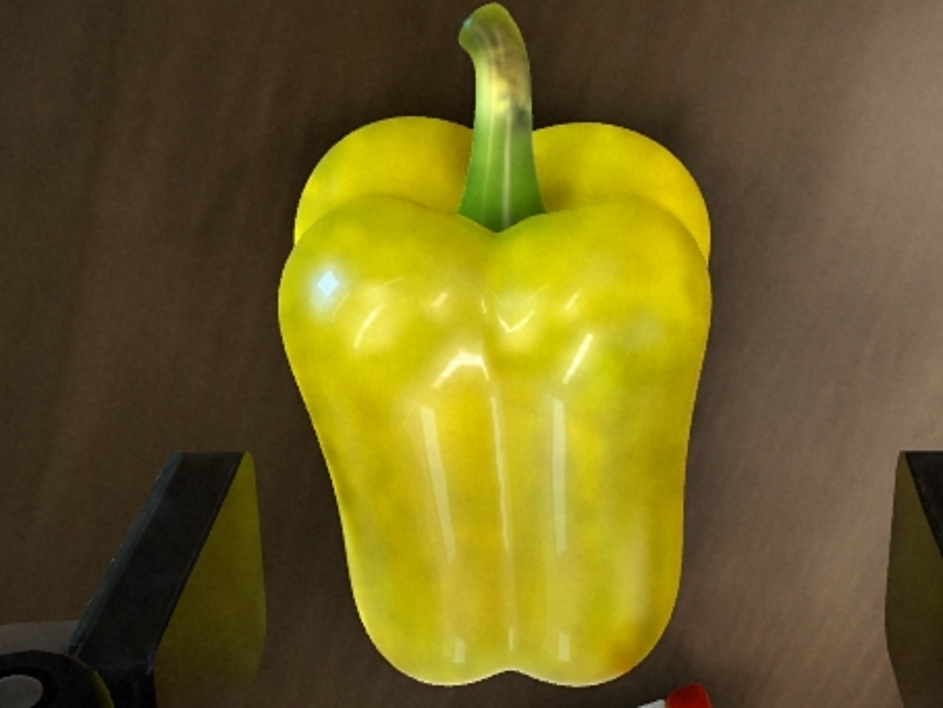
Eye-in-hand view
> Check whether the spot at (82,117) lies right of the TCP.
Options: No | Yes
No
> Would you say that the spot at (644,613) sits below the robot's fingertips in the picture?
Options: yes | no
yes
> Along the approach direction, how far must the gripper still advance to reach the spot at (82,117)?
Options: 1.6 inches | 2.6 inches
1.6 inches
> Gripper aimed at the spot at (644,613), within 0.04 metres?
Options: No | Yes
Yes
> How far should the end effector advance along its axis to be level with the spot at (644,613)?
0.3 inches
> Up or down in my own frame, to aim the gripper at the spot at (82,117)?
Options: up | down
up
